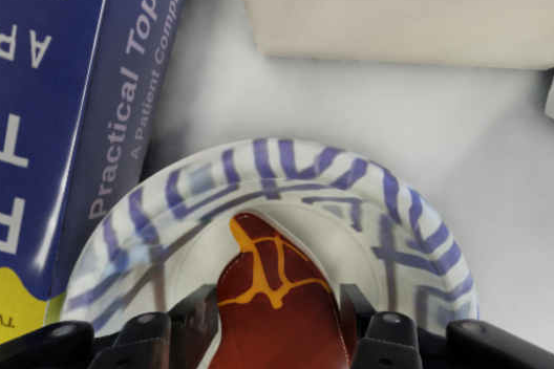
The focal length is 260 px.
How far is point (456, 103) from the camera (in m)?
0.119
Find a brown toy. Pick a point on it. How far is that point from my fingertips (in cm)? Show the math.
Where the fingertips would meet: at (279, 301), depth ≈ 12.0 cm
Brown toy: at (280, 357), depth ≈ 11.0 cm
Forward = object depth − fingertip depth = 11.0 − 12.0 = -1.0 cm
Right of the fingertips ≈ 0.1 cm
Down from the fingertips ≈ 2.1 cm
Straight-line distance = √(forward² + right² + down²) = √((-1.0)² + 0.1² + 2.1²) = 2.3 cm
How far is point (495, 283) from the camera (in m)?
0.130
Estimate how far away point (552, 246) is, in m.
0.128
